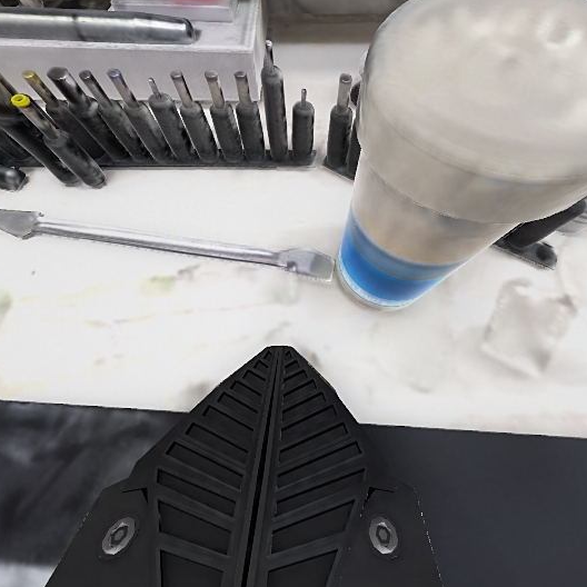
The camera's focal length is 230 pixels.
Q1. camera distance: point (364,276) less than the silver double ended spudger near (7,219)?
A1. yes

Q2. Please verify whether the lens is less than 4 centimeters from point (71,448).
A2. no

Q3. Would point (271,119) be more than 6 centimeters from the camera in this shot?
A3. yes

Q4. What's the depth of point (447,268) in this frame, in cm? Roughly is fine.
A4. 6 centimeters

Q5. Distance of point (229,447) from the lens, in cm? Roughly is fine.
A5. 5 centimeters

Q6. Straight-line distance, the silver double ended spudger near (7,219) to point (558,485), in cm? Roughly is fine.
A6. 26 centimeters

